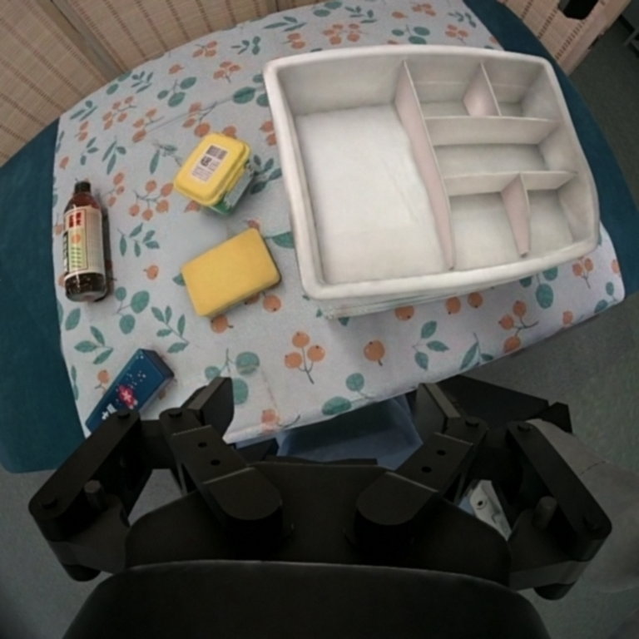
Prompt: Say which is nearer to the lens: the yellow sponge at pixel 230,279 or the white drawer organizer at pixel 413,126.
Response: white drawer organizer

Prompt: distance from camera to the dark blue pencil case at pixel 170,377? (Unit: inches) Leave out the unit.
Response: 15.3

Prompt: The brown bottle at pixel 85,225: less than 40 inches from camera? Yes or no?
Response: yes

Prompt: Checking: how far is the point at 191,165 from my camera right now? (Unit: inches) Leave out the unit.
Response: 13.5

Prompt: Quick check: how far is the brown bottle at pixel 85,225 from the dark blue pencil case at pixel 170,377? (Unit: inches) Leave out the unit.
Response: 10.1

